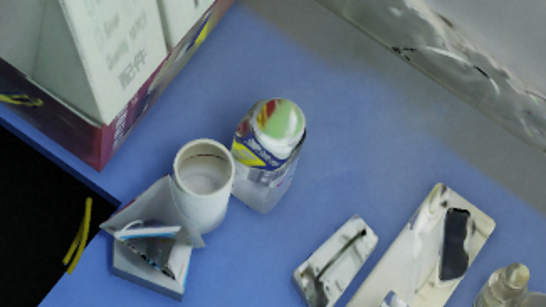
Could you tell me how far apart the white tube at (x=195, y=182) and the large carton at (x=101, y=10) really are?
0.2 m

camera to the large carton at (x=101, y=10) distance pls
1.8 m

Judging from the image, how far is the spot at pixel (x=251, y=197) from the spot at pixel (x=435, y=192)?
0.2 m

